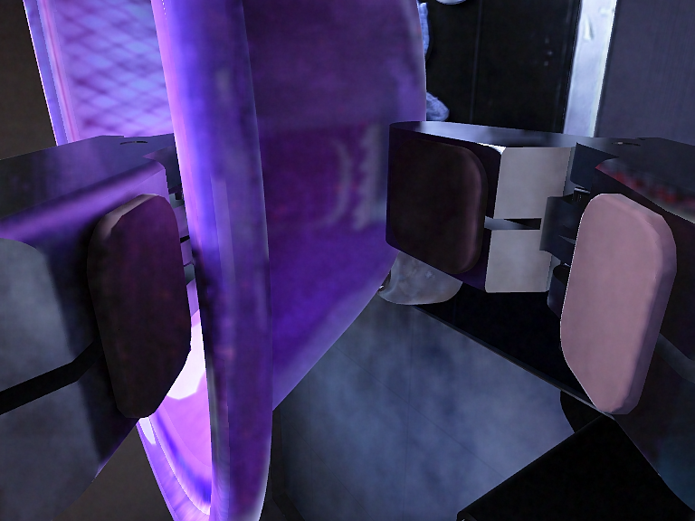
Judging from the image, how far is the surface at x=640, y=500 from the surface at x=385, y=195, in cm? 52.5 cm
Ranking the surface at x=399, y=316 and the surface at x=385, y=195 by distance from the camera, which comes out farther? The surface at x=399, y=316
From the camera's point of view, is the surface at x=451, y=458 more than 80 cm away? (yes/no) Yes
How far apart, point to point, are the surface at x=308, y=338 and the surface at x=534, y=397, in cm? 138.1 cm
